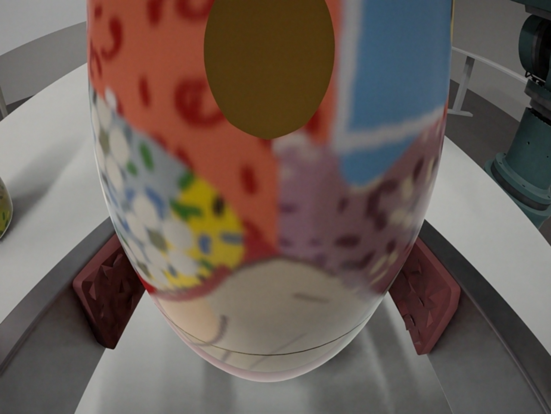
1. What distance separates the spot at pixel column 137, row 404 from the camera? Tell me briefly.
About 76mm from the camera.
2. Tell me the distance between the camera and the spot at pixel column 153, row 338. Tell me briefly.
About 98mm from the camera.
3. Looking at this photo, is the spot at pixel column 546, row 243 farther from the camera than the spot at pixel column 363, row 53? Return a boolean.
True
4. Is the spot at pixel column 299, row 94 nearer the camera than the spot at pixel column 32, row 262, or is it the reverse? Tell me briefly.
The spot at pixel column 299, row 94 is closer.
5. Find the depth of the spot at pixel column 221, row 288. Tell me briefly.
Somewhere near 26mm.
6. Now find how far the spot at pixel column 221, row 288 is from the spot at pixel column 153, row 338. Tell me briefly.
Estimated: 97mm.
